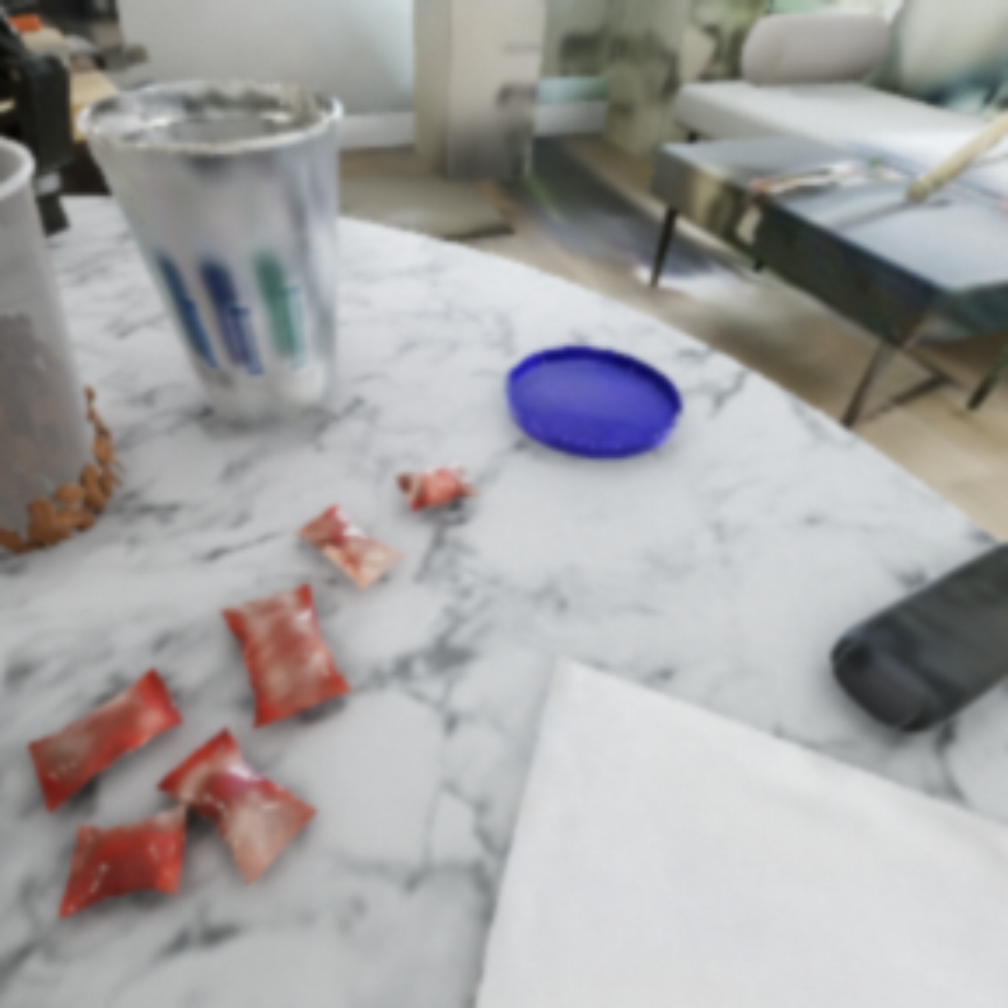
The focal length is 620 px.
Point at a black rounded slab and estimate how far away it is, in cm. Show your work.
Pixel: (897, 652)
Edges: (934, 577), (997, 686)
Size in pixels = √((997 - 934)² + (686 - 577)²) = 126 px
Physical size ≈ 4.0 cm
Depth = focal length · physical size / size in pixels = 620 · 4.0 / 126 = 19.7 cm
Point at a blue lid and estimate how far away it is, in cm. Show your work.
Pixel: (565, 411)
Edges: (504, 402), (681, 402)
Size in pixels = 681 - 504 = 177 px
Physical size ≈ 8.9 cm
Depth = focal length · physical size / size in pixels = 620 · 8.9 / 177 = 31.2 cm
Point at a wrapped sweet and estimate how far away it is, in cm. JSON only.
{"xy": [124, 722], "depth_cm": 18.3}
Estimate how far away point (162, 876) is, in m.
0.157
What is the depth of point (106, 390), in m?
0.317
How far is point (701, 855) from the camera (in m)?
0.167
